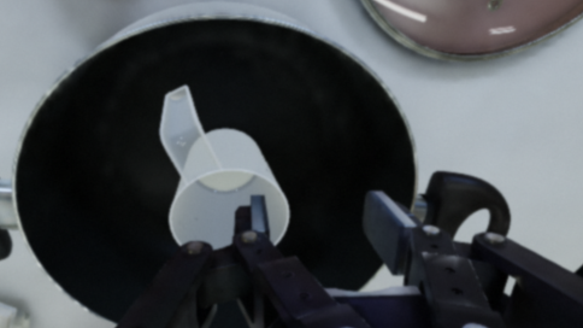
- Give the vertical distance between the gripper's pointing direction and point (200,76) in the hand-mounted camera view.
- Looks like 2.0 inches up.
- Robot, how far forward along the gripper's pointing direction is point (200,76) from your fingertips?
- Roughly 5.2 inches.
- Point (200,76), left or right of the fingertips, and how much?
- 2.6 inches left, roughly.
